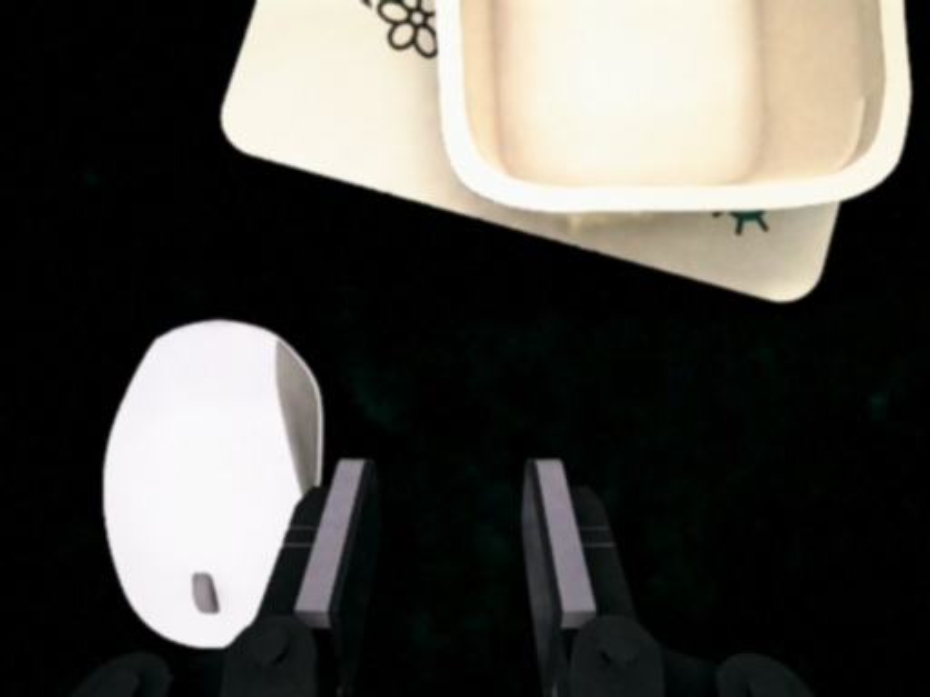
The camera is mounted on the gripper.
Operator: Side of the point at 901,51 with respect to the end effector: left or right?
(a) left
(b) right
Robot: b
Operator: quick check: the point at 173,392 left or right of the tool tip
(a) left
(b) right
Robot: a
Operator: move needed by the fingertips to reach the point at 832,91, gripper frame
(a) right 10.7 cm; down 6.6 cm; forward 9.8 cm
(b) right 10.7 cm; up 6.6 cm; forward 9.8 cm
(c) left 10.7 cm; down 6.6 cm; forward 9.8 cm
(d) left 10.7 cm; up 6.6 cm; forward 9.8 cm
Robot: b
Operator: For the gripper to line up with the point at 901,51, what vertical move in the tool frame is needed?
(a) up 7.7 cm
(b) down 7.7 cm
Robot: a
Operator: In the direction the gripper is pointing, how far off is the point at 901,51?
(a) 8.6 cm
(b) 5.4 cm
Robot: a
Operator: If the hand keeps moving straight where it points, how far until the fingertips are level with the point at 173,392?
(a) 5.5 cm
(b) 2.6 cm
(c) 11.8 cm
Robot: a
